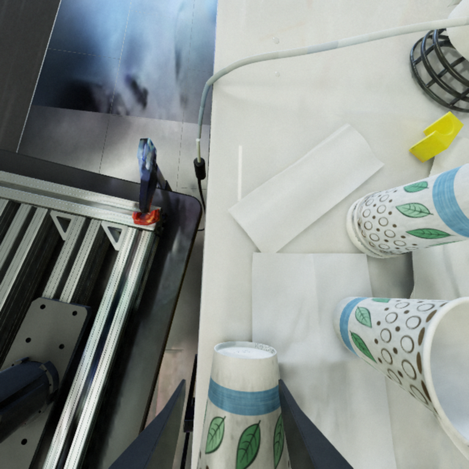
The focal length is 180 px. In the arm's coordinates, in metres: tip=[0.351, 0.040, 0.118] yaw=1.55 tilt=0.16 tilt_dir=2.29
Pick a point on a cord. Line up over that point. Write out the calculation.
Cord: at (444, 23)
Where the gripper would land: (226, 355)
Gap right in the picture ≈ 0.243 m
Gap up in the picture ≈ 0.371 m
Picture right, in the arm's axes = (cos(yaw), sin(yaw)) = (cos(1.55), sin(1.55)) = (0.021, 1.000)
Picture up, in the arm's axes = (-sin(yaw), cos(yaw)) = (-1.000, 0.021)
Move = gap right · picture right + gap up · picture up = 0.243 · (0.021, 1.000) + 0.371 · (-1.000, 0.021) = (-0.366, 0.251) m
Goal = tip + move = (0.351, 0.040) + (-0.366, 0.251) = (-0.015, 0.291) m
Distance to move = √((-0.366)² + 0.251²) = 0.444 m
Lined up before moving (within 0.02 m)? 0.444 ≥ 0.02, so no
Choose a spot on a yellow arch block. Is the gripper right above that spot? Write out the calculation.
Yellow arch block: at (433, 144)
Where the gripper would land: (226, 355)
Gap right in the picture ≈ 0.296 m
Gap up in the picture ≈ 0.267 m
Picture right, in the arm's axes = (cos(yaw), sin(yaw)) = (cos(1.55), sin(1.55)) = (0.021, 1.000)
Picture up, in the arm's axes = (-sin(yaw), cos(yaw)) = (-1.000, 0.021)
Move = gap right · picture right + gap up · picture up = 0.296 · (0.021, 1.000) + 0.267 · (-1.000, 0.021) = (-0.261, 0.302) m
Goal = tip + move = (0.351, 0.040) + (-0.261, 0.302) = (0.090, 0.342) m
Distance to move = √((-0.261)² + 0.302²) = 0.399 m
Lined up (within 0.02 m)? 0.399 ≥ 0.02, so no
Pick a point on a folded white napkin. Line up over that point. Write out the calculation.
Folded white napkin: at (314, 171)
Where the gripper would land: (226, 355)
Gap right in the picture ≈ 0.119 m
Gap up in the picture ≈ 0.224 m
Picture right, in the arm's axes = (cos(yaw), sin(yaw)) = (cos(1.55), sin(1.55)) = (0.021, 1.000)
Picture up, in the arm's axes = (-sin(yaw), cos(yaw)) = (-1.000, 0.021)
Move = gap right · picture right + gap up · picture up = 0.119 · (0.021, 1.000) + 0.224 · (-1.000, 0.021) = (-0.222, 0.124) m
Goal = tip + move = (0.351, 0.040) + (-0.222, 0.124) = (0.129, 0.164) m
Distance to move = √((-0.222)² + 0.124²) = 0.254 m
Lined up before moving (within 0.02 m)? 0.254 ≥ 0.02, so no
